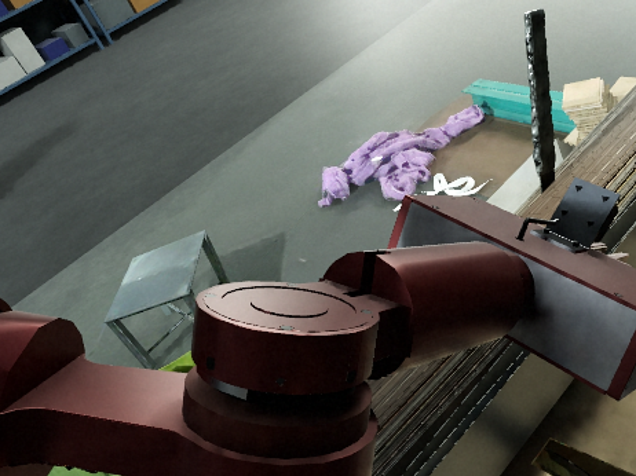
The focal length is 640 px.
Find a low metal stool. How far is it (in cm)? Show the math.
Pixel: (161, 285)
Edge pixels: (120, 339), (209, 239)
Span in the image = √((209 - 120)² + (339 - 239)²) = 134 px
True span ≈ 35.9 cm
Depth = focal length · true span / span in the image = 640 · 35.9 / 134 = 171.5 cm
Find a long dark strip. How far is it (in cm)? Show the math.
Pixel: (536, 35)
Edge pixels: (534, 9), (546, 188)
Span in the image = √((546 - 534)² + (188 - 9)²) = 179 px
True span ≈ 14.6 cm
Depth = focal length · true span / span in the image = 640 · 14.6 / 179 = 52.2 cm
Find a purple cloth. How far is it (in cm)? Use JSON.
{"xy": [387, 165], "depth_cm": 203.3}
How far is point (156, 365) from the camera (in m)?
1.72
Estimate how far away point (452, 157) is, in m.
2.01
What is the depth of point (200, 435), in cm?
18.4
